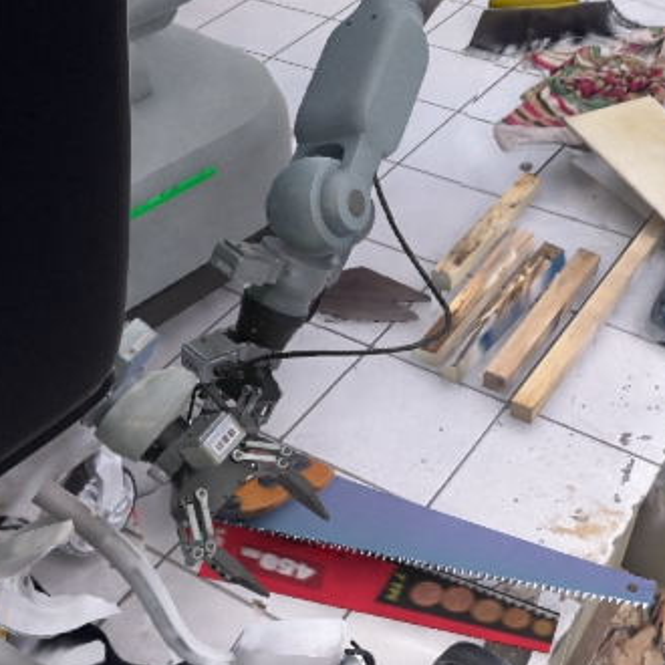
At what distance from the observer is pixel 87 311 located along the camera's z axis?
0.54 m

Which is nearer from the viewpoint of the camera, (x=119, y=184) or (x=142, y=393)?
(x=119, y=184)

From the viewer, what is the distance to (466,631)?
0.93 m

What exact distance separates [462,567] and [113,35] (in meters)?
0.66

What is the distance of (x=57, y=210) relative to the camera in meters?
0.46

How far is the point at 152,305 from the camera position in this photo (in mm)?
1210

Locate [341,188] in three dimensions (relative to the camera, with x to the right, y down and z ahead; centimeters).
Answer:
(0.9, -13.3, 93.0)

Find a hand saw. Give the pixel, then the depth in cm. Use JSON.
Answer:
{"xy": [369, 506], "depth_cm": 99.5}

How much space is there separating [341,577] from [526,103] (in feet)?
3.42

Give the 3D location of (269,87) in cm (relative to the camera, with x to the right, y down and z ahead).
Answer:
(-8.0, -31.0, 128.7)

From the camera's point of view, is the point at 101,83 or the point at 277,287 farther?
the point at 277,287

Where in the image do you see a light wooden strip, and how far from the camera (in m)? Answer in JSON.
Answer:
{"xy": [579, 331], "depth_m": 1.227}

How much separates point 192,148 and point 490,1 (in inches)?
40.78

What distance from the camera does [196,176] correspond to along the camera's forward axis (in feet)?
3.88

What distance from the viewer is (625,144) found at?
4.749 feet

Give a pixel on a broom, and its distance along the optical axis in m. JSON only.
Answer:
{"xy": [500, 37], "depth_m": 1.893}

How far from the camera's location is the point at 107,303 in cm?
55.0

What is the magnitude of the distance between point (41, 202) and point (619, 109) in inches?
48.76

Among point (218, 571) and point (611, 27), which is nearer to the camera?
point (218, 571)

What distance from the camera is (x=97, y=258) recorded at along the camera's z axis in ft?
1.68
